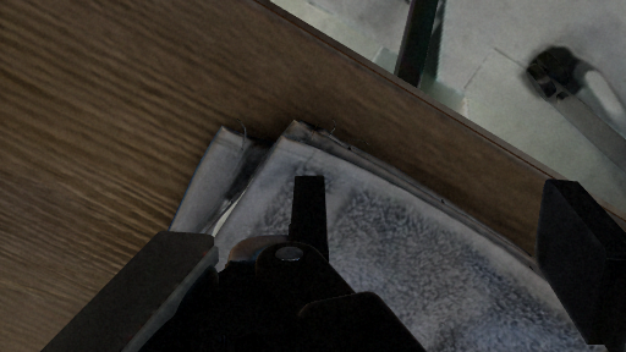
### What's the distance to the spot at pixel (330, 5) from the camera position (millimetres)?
Somewhere near 966 mm.

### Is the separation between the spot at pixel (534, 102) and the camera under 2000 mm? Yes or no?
Yes

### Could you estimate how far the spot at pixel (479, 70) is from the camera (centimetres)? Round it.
Estimated at 102 cm.

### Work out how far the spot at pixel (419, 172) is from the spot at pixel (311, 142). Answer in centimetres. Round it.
5 cm or so.

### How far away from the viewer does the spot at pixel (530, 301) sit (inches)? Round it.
11 in or so.

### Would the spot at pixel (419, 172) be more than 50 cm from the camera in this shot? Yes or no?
No

